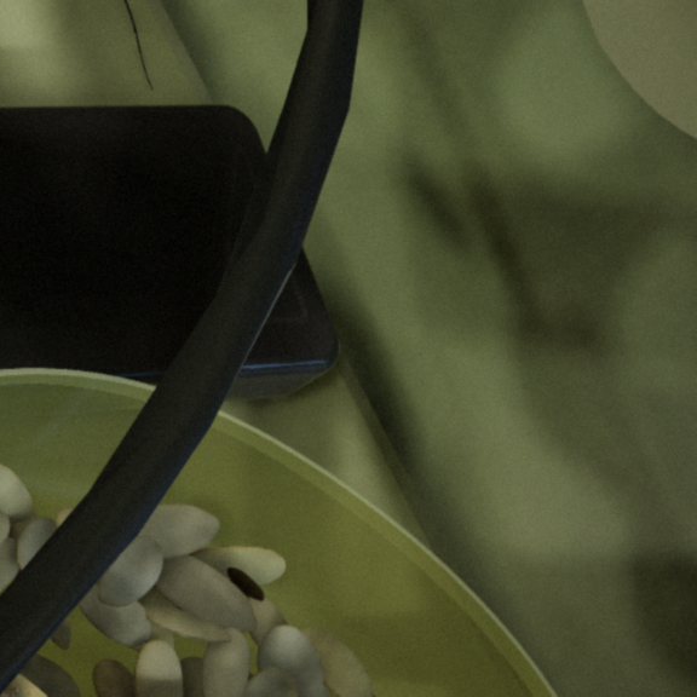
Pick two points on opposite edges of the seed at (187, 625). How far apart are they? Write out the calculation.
True size ≈ 1.6 cm
Edges: (145, 611), (232, 640)
Size in pixels = sqrt((232 - 145)^2 + (640 - 611)^2) = 92 px
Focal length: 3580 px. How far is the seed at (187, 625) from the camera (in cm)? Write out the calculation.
Distance from the camera = focal length * true size / size in pixels = 3580 * 1.6 / 92 = 62.3 cm
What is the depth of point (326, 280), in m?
0.661
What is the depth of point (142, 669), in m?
0.584
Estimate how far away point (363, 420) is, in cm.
65.1
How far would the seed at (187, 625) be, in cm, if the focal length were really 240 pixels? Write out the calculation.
Distance from the camera = focal length * true size / size in pixels = 240 * 1.6 / 92 = 4.2 cm
